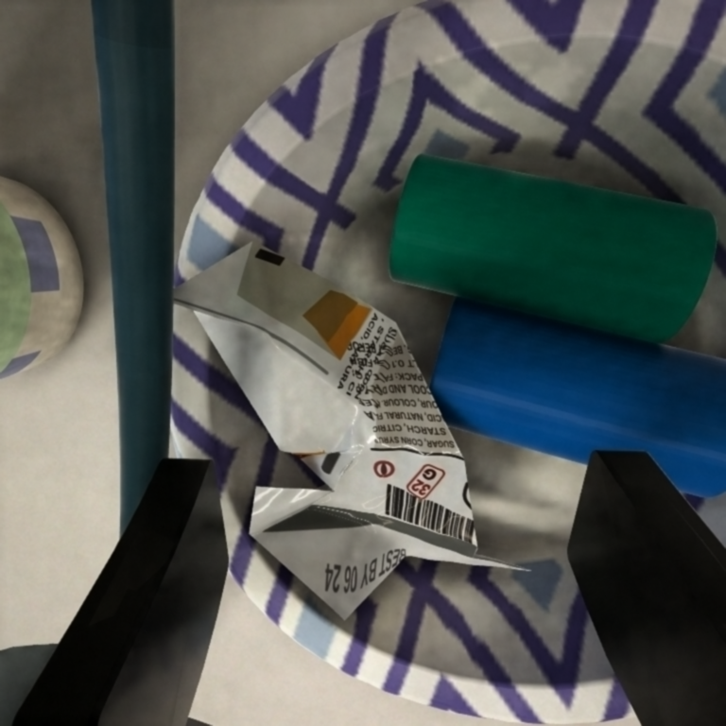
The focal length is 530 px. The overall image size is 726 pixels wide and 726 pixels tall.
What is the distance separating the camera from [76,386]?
0.17 m

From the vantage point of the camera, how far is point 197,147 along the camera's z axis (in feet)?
0.48

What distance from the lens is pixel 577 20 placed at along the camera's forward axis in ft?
0.29

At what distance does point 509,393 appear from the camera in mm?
107

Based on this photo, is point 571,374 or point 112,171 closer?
point 112,171

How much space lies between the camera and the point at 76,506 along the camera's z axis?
175 mm

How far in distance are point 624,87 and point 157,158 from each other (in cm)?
8.7

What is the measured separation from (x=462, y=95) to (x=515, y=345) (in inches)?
2.00

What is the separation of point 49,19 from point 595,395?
0.17 meters

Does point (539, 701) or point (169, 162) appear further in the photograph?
point (539, 701)

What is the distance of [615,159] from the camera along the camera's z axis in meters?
0.12

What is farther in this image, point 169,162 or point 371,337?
point 371,337

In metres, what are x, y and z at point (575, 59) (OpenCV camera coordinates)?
(0.038, -0.055, 0.096)

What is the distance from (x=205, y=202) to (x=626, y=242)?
0.08m

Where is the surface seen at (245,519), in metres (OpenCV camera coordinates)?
(-0.026, 0.035, 0.119)

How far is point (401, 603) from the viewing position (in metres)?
0.13

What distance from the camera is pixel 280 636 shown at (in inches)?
6.56
